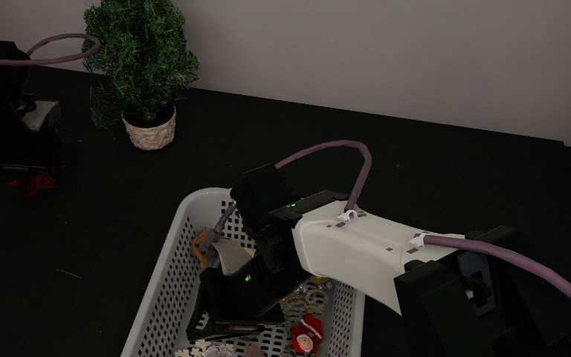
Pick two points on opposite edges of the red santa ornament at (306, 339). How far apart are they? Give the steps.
True size ~ 4.8 cm
Opposite edges: (304, 317), (308, 352)
Size in the image = sqrt((308 - 304)**2 + (352 - 317)**2) = 35 px
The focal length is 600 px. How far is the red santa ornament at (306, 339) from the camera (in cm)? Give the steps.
Distance from the camera = focal length * true size / size in the image = 600 * 4.8 / 35 = 82.3 cm
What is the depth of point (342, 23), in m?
1.057
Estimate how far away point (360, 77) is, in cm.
113.0
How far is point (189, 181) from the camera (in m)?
1.022
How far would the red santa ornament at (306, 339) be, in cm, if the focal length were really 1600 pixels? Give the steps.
Distance from the camera = focal length * true size / size in the image = 1600 * 4.8 / 35 = 219.4 cm
